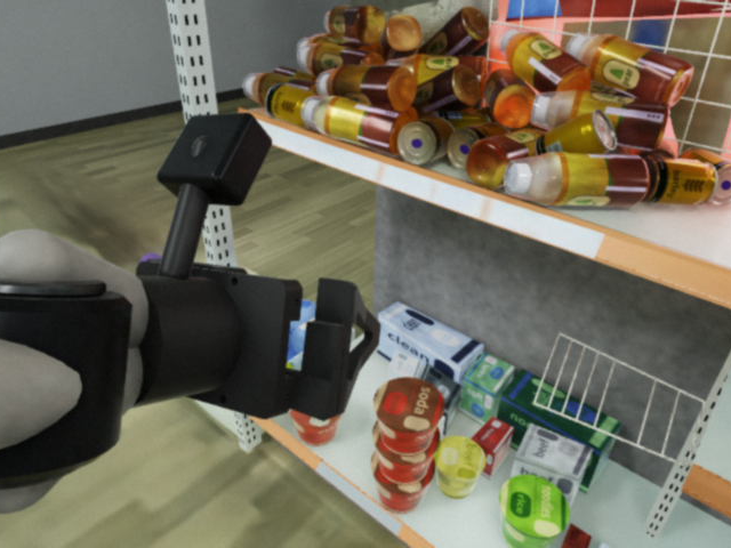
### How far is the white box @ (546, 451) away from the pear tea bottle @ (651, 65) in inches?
31.6

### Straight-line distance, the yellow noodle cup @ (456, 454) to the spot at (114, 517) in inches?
33.8

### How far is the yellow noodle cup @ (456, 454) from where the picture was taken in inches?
47.7

